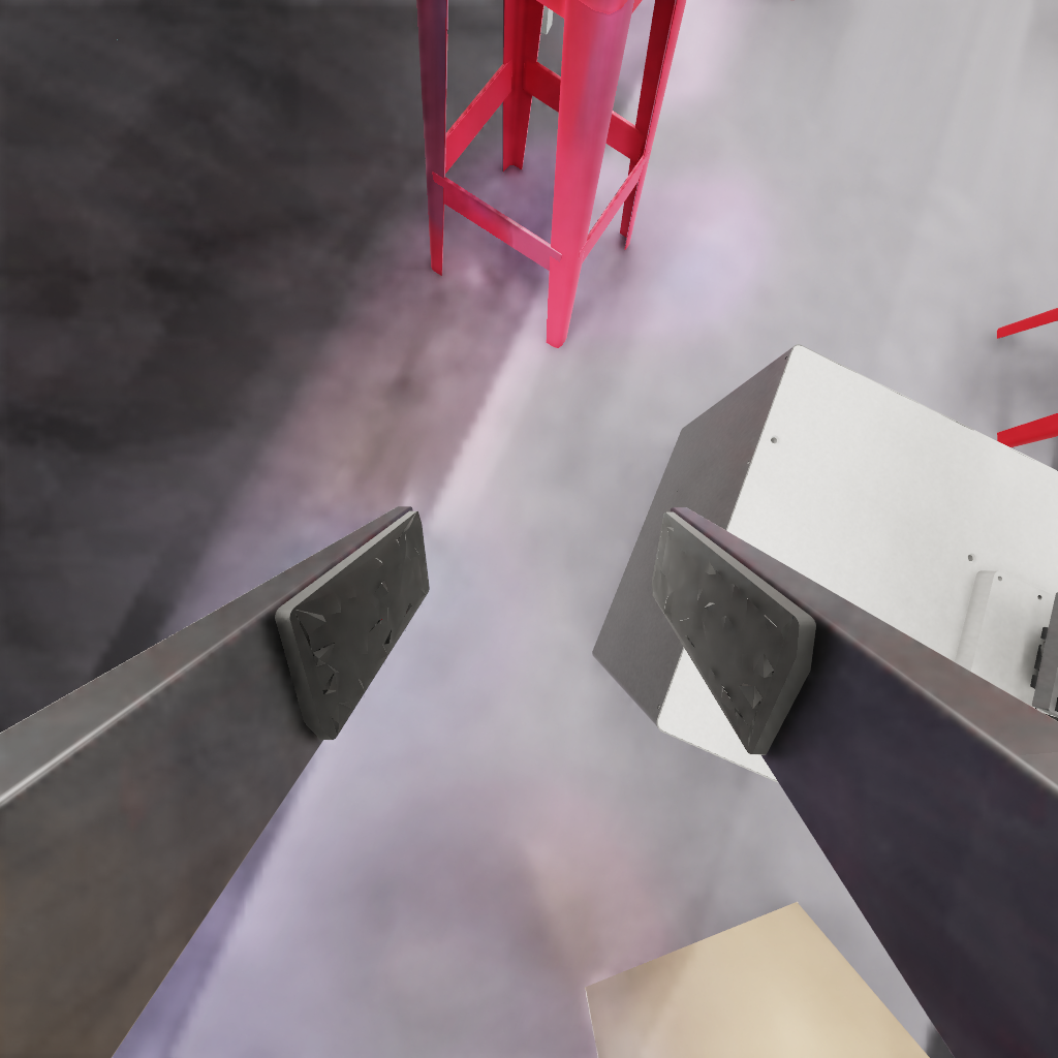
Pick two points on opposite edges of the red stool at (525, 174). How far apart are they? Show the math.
True size ≈ 42.6 cm
Edges: (425, 174), (645, 174)
Apparent size = 645 − 425 = 220 px
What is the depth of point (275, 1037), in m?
0.564
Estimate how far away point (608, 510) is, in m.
0.711
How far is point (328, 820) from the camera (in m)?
0.605
